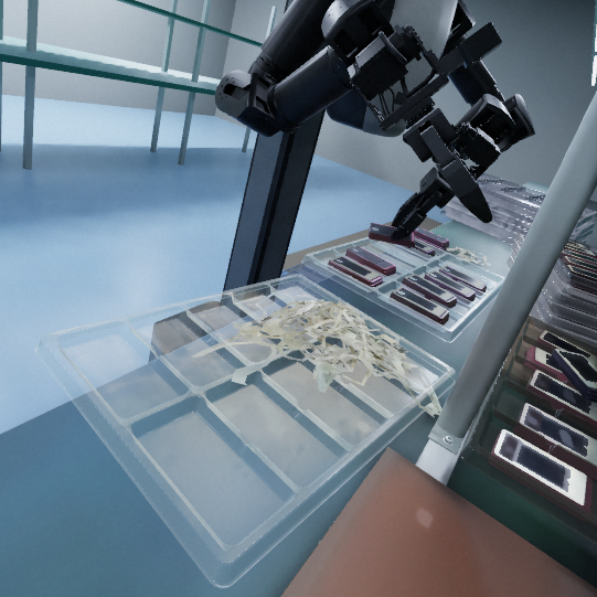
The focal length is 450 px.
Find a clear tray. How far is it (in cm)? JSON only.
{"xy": [386, 252], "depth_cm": 107.7}
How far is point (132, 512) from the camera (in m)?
0.352
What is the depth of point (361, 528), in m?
0.384
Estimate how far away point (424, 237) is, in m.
1.222
